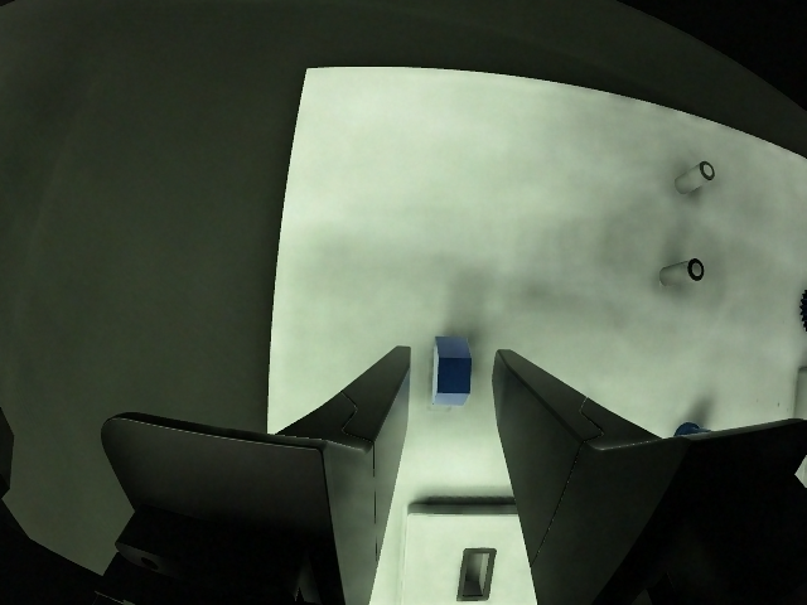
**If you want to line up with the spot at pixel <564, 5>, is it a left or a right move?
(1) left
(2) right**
(2) right

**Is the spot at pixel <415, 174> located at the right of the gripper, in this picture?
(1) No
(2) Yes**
(1) No

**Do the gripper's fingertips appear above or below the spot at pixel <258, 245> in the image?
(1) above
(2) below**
(2) below

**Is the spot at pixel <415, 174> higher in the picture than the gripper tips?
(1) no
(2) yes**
(2) yes

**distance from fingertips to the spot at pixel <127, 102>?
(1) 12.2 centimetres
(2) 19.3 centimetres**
(2) 19.3 centimetres

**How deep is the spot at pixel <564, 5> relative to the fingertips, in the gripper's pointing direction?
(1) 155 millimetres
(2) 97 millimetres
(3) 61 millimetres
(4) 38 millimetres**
(2) 97 millimetres

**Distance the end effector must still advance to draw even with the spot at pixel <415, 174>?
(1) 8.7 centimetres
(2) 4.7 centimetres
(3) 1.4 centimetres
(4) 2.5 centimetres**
(2) 4.7 centimetres

